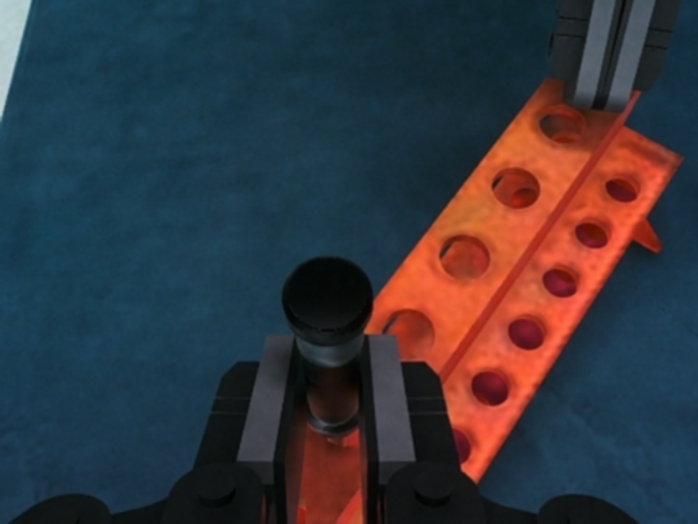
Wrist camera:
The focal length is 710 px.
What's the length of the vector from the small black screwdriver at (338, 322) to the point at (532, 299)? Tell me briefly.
roughly 4.9 inches
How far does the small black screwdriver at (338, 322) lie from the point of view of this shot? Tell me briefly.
4.0 inches from the camera.
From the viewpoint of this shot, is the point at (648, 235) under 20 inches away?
yes
